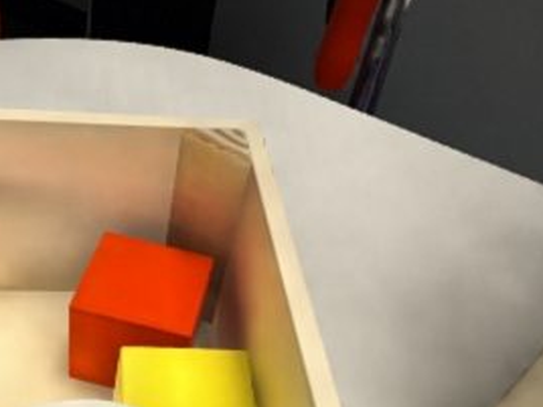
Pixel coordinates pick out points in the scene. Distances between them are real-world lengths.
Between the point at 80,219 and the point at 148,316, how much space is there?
0.126 feet

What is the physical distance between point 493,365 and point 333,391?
0.116 metres

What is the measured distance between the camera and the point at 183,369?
140 millimetres

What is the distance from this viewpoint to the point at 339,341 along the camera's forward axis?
20.2cm

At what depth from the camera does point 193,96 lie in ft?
0.982

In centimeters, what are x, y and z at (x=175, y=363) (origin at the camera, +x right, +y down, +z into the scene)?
(-2.1, 3.5, 14.0)

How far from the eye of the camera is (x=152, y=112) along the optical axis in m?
0.283

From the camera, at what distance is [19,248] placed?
175 millimetres

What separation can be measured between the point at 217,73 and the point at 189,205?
158 millimetres

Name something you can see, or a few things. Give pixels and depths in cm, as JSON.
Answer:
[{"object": "red block", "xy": [173, 282], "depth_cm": 16.2}]

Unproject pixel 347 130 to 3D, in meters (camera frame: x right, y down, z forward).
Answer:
(0.030, -0.029, 0.300)

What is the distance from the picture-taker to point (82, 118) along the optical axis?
0.155 metres

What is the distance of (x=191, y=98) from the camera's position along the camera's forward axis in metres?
0.298

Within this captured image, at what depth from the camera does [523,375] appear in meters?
0.134
